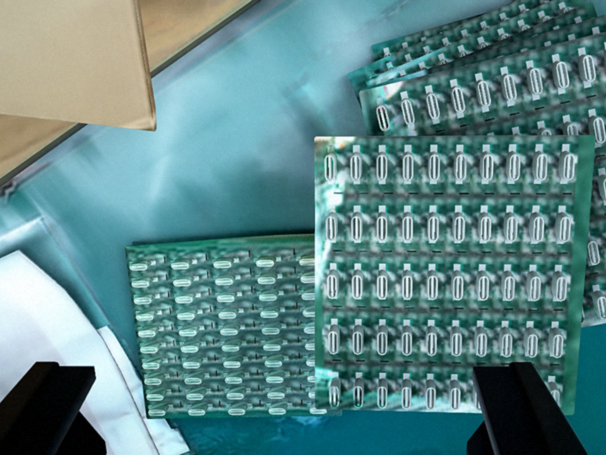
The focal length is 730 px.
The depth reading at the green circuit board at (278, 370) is 32.2 centimeters.
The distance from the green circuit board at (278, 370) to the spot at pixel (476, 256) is 13.3 centimeters.
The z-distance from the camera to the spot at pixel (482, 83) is 20.9 centimeters.
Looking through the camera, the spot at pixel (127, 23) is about 12.8 centimeters away.
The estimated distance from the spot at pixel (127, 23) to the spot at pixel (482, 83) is 11.6 centimeters.
